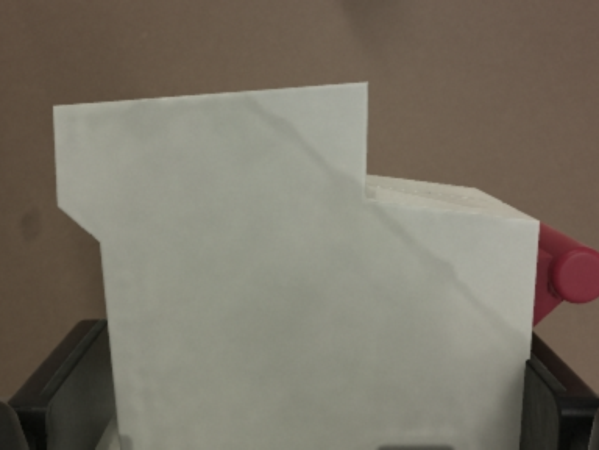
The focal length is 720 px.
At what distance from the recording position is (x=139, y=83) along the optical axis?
33.5 centimetres

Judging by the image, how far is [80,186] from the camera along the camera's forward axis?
9.8 centimetres

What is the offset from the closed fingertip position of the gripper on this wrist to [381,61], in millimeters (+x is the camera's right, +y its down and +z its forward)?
(36, -97, 186)

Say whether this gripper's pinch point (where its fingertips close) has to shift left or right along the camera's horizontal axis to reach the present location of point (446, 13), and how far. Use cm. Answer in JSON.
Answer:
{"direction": "right", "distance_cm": 6.5}

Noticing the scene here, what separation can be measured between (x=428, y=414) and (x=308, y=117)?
45 mm

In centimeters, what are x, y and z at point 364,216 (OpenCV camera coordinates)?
(0.9, -0.1, 9.9)

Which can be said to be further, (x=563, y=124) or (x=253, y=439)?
(x=563, y=124)

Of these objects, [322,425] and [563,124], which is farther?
[563,124]

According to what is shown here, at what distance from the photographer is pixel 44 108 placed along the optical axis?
0.339m

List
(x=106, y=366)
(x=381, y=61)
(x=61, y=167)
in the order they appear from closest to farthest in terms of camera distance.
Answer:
(x=61, y=167)
(x=106, y=366)
(x=381, y=61)

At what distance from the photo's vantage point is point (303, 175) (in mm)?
98

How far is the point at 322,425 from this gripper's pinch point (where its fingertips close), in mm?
29

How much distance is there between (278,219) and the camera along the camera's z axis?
99 mm

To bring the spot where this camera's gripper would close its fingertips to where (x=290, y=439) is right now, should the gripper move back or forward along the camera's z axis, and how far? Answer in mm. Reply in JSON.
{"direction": "back", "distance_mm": 28}

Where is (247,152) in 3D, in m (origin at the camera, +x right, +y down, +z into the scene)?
(-0.007, -0.010, 0.097)

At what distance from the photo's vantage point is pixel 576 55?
0.305 metres

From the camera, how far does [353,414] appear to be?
10.4cm

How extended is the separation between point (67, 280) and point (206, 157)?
23.0 centimetres

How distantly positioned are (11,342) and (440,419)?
0.244 metres

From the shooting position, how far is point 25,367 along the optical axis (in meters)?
0.297

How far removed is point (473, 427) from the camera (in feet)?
0.342

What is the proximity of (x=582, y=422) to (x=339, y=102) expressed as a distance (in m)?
0.050

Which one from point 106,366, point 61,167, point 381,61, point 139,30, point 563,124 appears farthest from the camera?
point 139,30

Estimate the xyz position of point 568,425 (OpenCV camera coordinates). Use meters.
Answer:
(0.033, 0.025, 0.089)

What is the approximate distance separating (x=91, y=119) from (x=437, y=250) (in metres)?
0.050

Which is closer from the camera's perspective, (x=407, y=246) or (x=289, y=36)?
(x=407, y=246)
